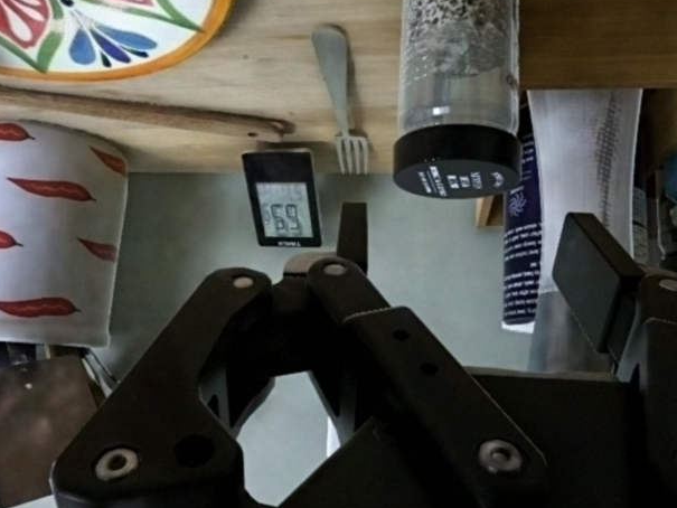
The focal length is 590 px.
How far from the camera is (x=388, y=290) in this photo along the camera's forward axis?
530 millimetres

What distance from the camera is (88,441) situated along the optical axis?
0.259 feet

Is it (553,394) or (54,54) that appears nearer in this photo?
(553,394)

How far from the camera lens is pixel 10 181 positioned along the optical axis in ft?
1.50

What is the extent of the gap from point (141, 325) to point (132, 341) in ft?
0.06

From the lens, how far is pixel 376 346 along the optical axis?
93mm

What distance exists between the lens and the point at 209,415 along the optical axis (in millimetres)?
84

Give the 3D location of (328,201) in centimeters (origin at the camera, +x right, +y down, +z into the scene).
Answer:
(-1.0, -4.9, 55.7)

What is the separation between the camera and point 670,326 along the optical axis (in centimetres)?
10.1

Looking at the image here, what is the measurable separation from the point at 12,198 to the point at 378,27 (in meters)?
0.32

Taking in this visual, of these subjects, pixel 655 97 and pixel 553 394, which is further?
pixel 655 97

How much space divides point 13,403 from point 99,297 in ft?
0.37

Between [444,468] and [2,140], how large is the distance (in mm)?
491

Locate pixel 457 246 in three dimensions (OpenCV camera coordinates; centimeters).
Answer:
(10.6, -0.7, 52.8)

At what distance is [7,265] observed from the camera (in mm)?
444

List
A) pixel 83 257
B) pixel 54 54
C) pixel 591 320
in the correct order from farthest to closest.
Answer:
pixel 83 257 → pixel 54 54 → pixel 591 320

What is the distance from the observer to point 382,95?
1.291ft
